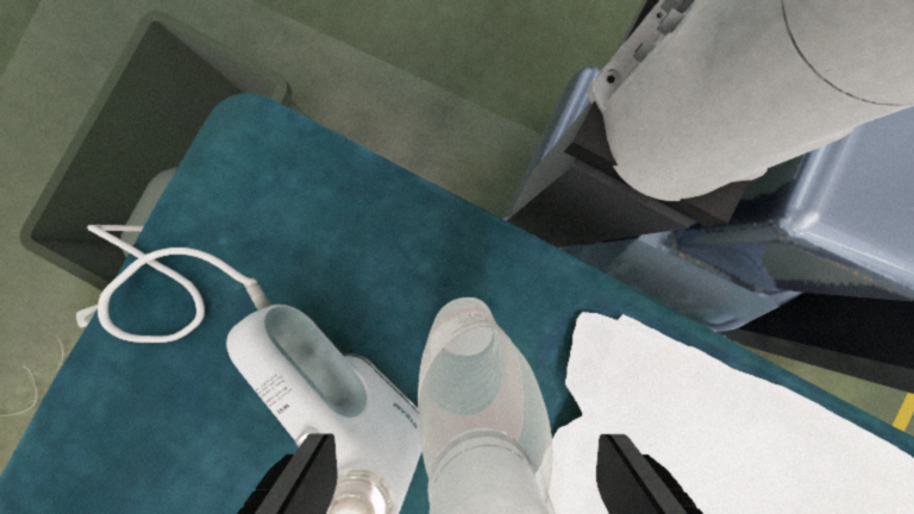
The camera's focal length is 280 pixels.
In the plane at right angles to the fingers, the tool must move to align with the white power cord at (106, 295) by 32.7 cm to the left and 0.3 cm up.
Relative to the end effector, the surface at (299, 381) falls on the left.
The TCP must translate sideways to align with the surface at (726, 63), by 15.9 cm to the right.
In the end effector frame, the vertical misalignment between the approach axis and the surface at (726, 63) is 16.7 cm up.
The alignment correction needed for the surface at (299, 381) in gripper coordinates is 11.8 cm to the left and 4.2 cm down.
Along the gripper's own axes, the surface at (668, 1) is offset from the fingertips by 17.3 cm to the right, 25.2 cm up and 17.7 cm forward.
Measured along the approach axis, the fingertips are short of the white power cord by 16.3 cm.
